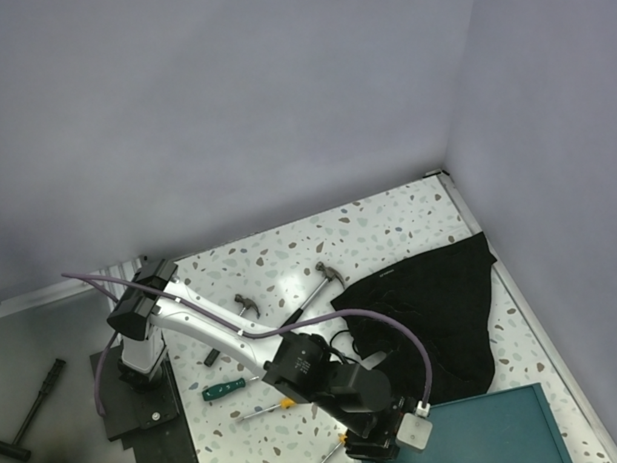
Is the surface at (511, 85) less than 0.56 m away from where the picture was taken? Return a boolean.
false

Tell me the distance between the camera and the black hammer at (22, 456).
1.3 m

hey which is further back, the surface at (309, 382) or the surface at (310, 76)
the surface at (310, 76)

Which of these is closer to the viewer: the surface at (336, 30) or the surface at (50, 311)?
the surface at (336, 30)

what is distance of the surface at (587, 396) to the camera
1.3 m

